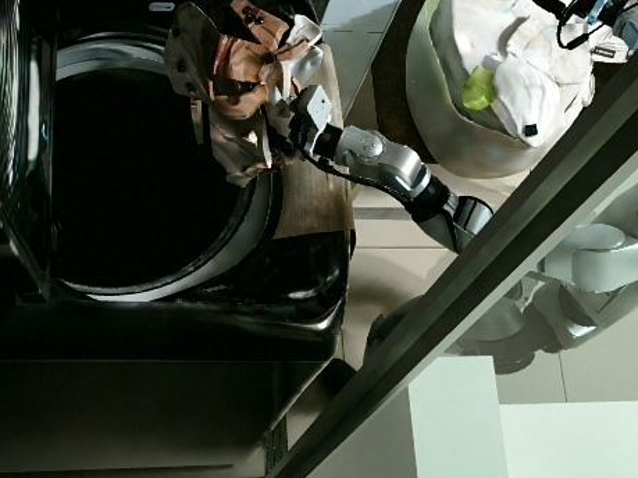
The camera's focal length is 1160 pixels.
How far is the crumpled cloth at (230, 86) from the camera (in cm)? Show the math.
Real span ≈ 18.2 cm
Opposite edges: (164, 65), (288, 106)
Span in the image = √((288 - 164)² + (106 - 65)²) = 131 px
Distance = focal length · real span / span in the image = 1160 · 18.2 / 131 = 161.2 cm
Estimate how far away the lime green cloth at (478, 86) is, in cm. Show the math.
Real span ≈ 7.3 cm
Opposite edges: (476, 66), (481, 108)
Span in the image = √((481 - 476)² + (108 - 66)²) = 42 px
Distance = focal length · real span / span in the image = 1160 · 7.3 / 42 = 201.6 cm
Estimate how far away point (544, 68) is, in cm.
205.4
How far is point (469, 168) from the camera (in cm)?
220.1
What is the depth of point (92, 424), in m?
1.96
